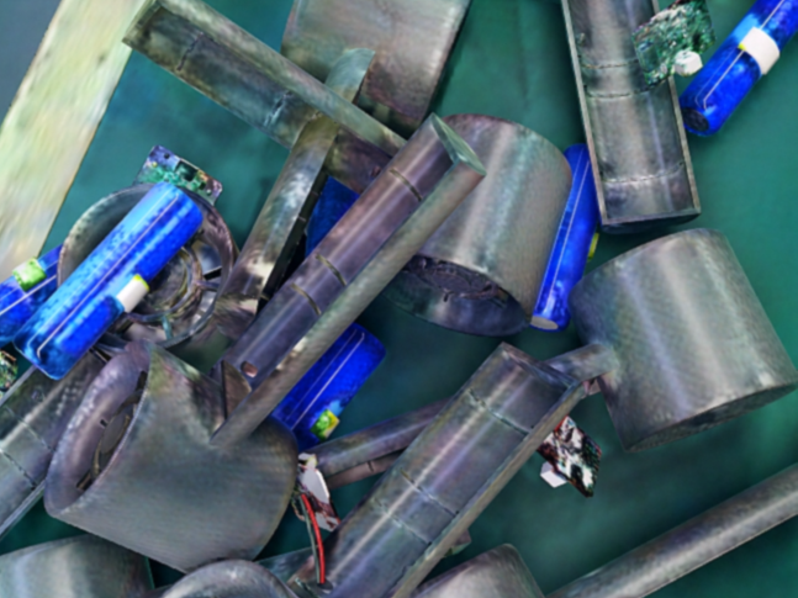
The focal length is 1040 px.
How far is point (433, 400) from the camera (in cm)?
34.2
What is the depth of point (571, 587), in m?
0.292
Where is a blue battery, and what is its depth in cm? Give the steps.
Location: (72, 319)
Opposite edges: (33, 364), (189, 197)
Span in pixels = √((189 − 33)² + (364 − 197)²) = 229 px
True span ≈ 6.3 cm
Depth = focal length × true span ÷ span in pixels = 1040 × 6.3 ÷ 229 = 28.6 cm
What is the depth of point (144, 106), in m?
0.381
